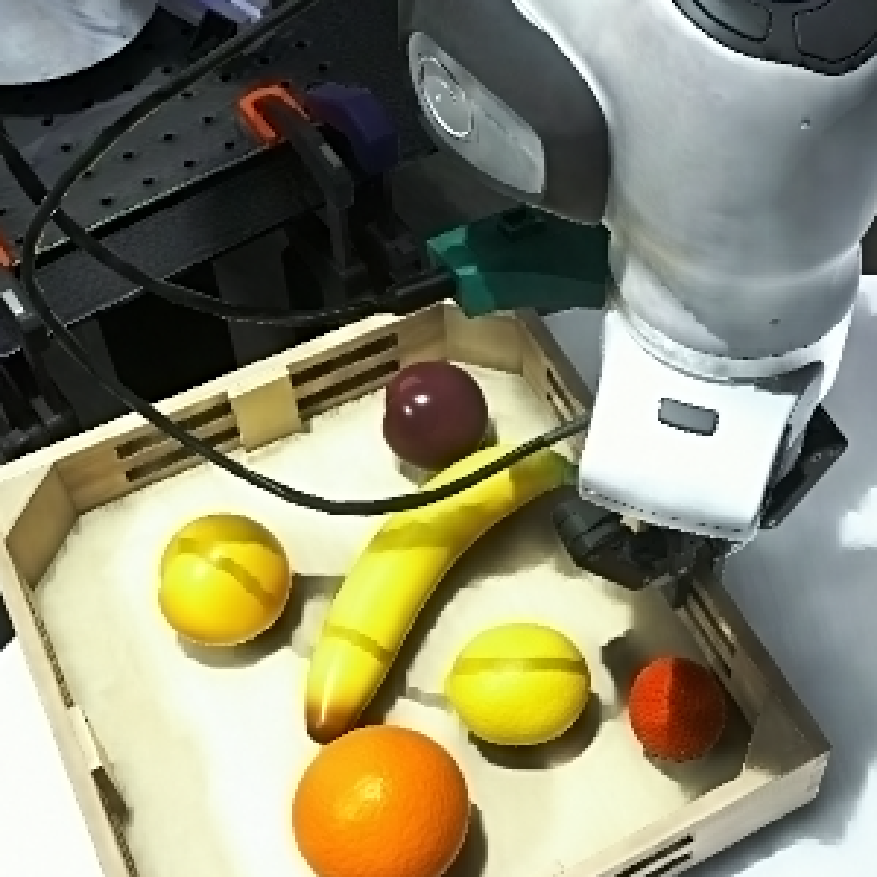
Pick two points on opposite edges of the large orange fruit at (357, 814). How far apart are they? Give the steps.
True size ≈ 7.1 cm
Opposite edges: (292, 814), (470, 814)
Apparent size = 470 - 292 = 178 px
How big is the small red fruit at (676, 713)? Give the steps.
True size ≈ 4.5 cm
Opposite edges: (676, 657), (676, 762)
Apparent size = 762 - 657 = 105 px
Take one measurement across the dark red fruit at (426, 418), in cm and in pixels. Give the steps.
True size ≈ 5.1 cm
Opposite edges: (383, 418), (488, 418)
Apparent size = 488 - 383 = 105 px
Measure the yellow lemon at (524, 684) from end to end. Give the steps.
True size ≈ 6.3 cm
Opposite edges: (444, 684), (589, 684)
Apparent size = 589 - 444 = 145 px
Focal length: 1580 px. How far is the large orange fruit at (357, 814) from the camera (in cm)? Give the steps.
Depth = focal length * true size / apparent size = 1580 * 7.1 / 178 = 63.0 cm
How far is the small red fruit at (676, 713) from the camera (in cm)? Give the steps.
Depth = focal length * true size / apparent size = 1580 * 4.5 / 105 = 67.7 cm
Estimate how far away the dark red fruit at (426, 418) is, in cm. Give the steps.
Depth = focal length * true size / apparent size = 1580 * 5.1 / 105 = 76.7 cm
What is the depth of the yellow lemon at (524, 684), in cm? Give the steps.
Depth = focal length * true size / apparent size = 1580 * 6.3 / 145 = 68.6 cm
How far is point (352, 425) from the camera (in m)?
0.808
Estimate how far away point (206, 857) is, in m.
0.671
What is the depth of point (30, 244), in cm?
55.2
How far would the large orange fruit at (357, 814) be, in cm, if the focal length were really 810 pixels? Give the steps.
Depth = focal length * true size / apparent size = 810 * 7.1 / 178 = 32.3 cm
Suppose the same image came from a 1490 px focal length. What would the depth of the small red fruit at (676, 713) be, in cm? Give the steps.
Depth = focal length * true size / apparent size = 1490 * 4.5 / 105 = 63.9 cm
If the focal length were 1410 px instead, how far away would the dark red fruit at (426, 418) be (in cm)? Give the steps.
Depth = focal length * true size / apparent size = 1410 * 5.1 / 105 = 68.5 cm
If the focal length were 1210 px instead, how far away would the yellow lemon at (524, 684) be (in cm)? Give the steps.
Depth = focal length * true size / apparent size = 1210 * 6.3 / 145 = 52.6 cm
